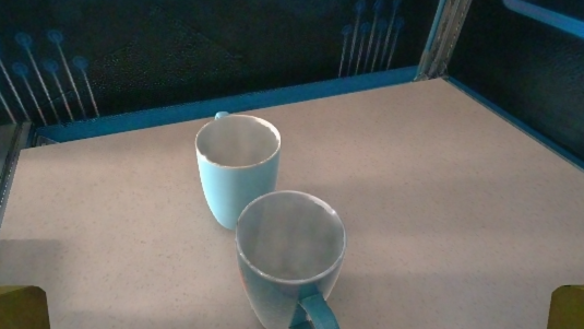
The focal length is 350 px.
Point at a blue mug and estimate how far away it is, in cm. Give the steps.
Location: (275, 281)
Endpoints: (240, 277), (336, 280)
Span in pixels = √((336 - 240)² + (280 - 277)²) = 96 px
Physical span ≈ 6.8 cm
Distance from the camera = focal length · physical span / span in pixels = 350 · 6.8 / 96 = 24.8 cm
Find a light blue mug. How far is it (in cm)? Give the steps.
Location: (235, 149)
Endpoints: (229, 229), (241, 115)
Span in pixels = √((241 - 229)² + (229 - 115)²) = 115 px
Physical span ≈ 12.1 cm
Distance from the camera = focal length · physical span / span in pixels = 350 · 12.1 / 115 = 36.8 cm
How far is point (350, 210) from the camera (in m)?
0.412
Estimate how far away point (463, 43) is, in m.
0.668
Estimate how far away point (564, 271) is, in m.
0.359
